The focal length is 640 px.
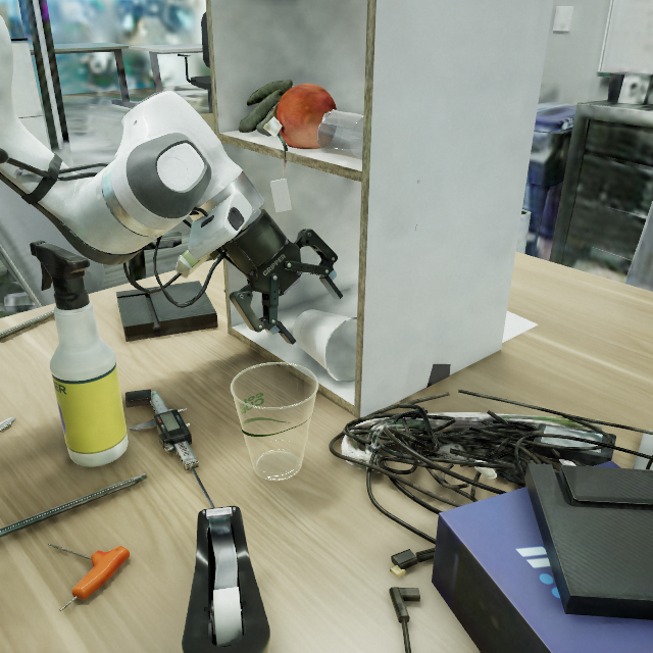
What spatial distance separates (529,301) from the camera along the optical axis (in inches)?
45.28

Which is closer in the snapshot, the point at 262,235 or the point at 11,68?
the point at 11,68

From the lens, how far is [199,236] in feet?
2.46

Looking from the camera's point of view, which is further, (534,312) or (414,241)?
(534,312)

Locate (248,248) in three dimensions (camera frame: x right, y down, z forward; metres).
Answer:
(-0.097, -0.097, 0.797)

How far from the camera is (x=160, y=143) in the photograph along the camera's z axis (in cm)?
69.2

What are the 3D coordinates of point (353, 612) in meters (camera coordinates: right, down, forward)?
(0.024, 0.251, 0.561)

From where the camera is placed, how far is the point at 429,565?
60.8cm

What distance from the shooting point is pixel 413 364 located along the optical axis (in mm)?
851

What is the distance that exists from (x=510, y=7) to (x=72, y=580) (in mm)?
755

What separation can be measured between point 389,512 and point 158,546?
23.3 cm

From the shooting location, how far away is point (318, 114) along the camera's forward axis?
0.76 metres

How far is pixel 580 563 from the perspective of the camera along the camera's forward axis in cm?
47.9

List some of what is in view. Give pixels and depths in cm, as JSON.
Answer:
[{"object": "digital caliper", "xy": [174, 442], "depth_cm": 75.9}, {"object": "clear plastic cup", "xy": [286, 403], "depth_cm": 74.2}, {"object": "spray bottle", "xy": [84, 366], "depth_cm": 67.7}, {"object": "black tape dispenser", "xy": [224, 626], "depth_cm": 48.2}]

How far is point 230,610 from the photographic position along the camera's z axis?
0.49m

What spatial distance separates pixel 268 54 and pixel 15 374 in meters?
0.57

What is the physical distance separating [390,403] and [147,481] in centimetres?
32.2

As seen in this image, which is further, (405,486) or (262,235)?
(262,235)
